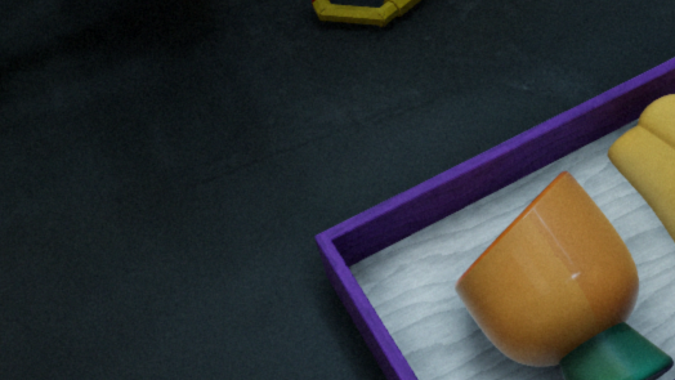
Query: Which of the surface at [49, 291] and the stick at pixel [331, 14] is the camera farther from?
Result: When the surface at [49, 291] and the stick at pixel [331, 14] are compared by camera distance, the farther is the stick at pixel [331, 14].
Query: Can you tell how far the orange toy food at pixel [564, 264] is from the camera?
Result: The orange toy food at pixel [564, 264] appears at a camera distance of 12.6 centimeters.
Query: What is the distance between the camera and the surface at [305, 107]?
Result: Judging by eye, the surface at [305, 107] is 22.2 centimeters from the camera.
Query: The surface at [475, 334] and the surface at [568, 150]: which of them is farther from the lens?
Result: From the camera's viewpoint, the farther of the surface at [475, 334] and the surface at [568, 150] is the surface at [568, 150].
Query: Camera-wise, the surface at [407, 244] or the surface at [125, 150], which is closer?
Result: For the surface at [407, 244] versus the surface at [125, 150], closer to the camera is the surface at [407, 244].
